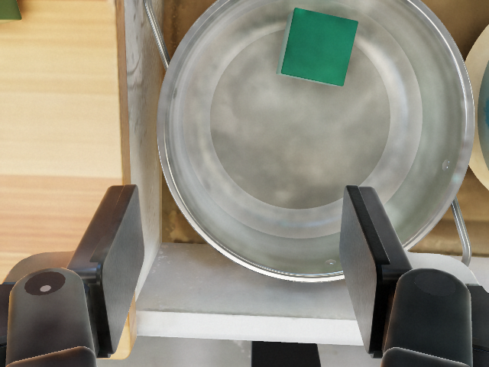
> The spot at x=312, y=133: left or right of the hand? Answer in a sentence.
To line up with the spot at x=312, y=133, the gripper must shift right.
> What planar nudge makes the fingers point straight at the spot at x=364, y=42? Answer in a sentence.
In the wrist camera view, aligning the jaws with the spot at x=364, y=42 takes a move of 6.1 cm right and 1.7 cm up.
> What's the range from the camera to the spot at x=310, y=144? Answer in a sentence.
The distance between the lens and the spot at x=310, y=144 is 27.7 cm.
> can u tell if the spot at x=310, y=144 is left or right of gripper
Answer in a sentence.
Relative to my fingers, the spot at x=310, y=144 is on my right.
> The spot at x=364, y=42 — how far ahead of the fingertips along the approach axis? Answer in a sentence.
The forward offset of the spot at x=364, y=42 from the gripper's fingertips along the gripper's pointing direction is 15.0 cm.
> In the direction the gripper is pointing, how far off is the spot at x=312, y=133? Answer in a sentence.
Along where the gripper points, the separation between its tips and the spot at x=312, y=133 is 13.9 cm.
